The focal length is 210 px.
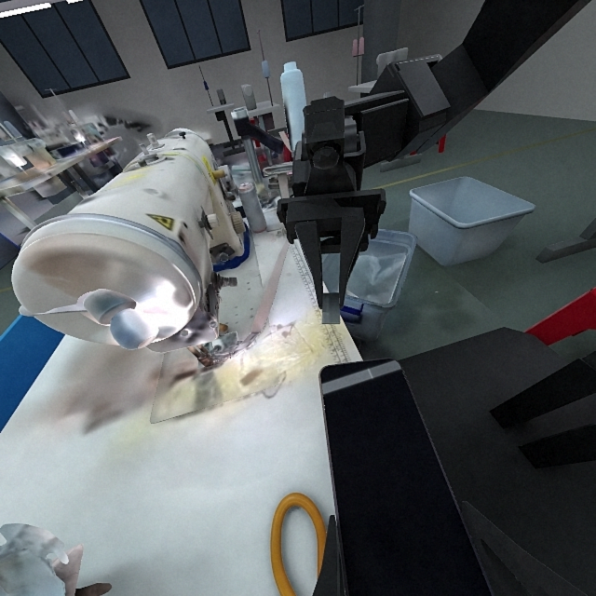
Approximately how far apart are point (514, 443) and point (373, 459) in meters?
0.764

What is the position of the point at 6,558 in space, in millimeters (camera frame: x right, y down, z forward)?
(-190, 170, 140)

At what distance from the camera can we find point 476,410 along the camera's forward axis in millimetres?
667

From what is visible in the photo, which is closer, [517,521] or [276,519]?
[276,519]

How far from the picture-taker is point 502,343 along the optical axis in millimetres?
792

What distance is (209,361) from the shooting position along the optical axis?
317mm

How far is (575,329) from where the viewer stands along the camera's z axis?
699 mm

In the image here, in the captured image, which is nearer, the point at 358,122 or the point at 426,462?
the point at 426,462

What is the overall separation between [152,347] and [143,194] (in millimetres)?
162

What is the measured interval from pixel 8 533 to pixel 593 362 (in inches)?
30.20

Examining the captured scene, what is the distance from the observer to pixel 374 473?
152mm

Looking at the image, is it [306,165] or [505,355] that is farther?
[505,355]

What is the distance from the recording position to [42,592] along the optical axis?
0.148 m

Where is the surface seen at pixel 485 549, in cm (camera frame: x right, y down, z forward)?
(10.2, 13.7, 11.7)

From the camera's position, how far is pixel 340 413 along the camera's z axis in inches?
7.11

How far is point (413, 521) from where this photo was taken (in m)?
0.134

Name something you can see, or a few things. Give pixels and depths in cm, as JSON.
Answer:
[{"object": "white sewing machine", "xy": [163, 198], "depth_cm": 20.3}]

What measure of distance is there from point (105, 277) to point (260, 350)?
22.3 cm
